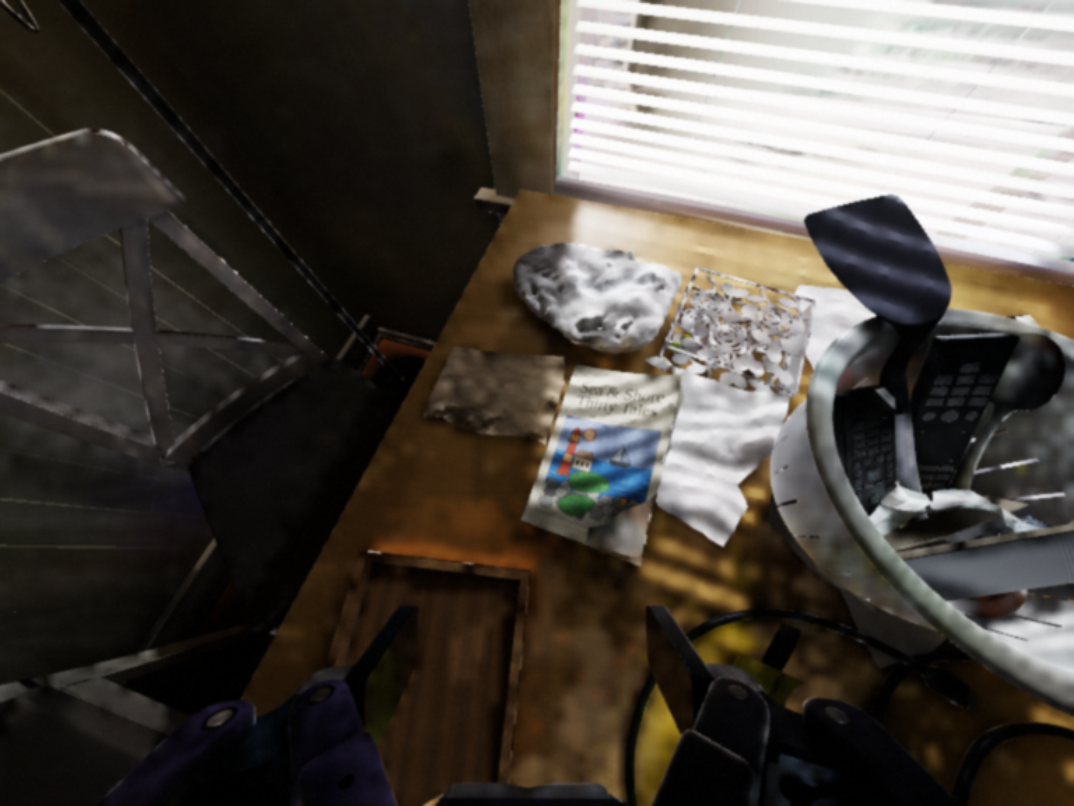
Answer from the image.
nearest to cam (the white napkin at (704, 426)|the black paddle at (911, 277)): black paddle
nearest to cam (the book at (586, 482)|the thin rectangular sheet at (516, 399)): book
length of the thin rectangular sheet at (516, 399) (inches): 6.3
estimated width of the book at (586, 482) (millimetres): 122
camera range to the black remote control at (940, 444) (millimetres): 279
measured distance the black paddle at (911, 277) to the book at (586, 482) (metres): 0.313
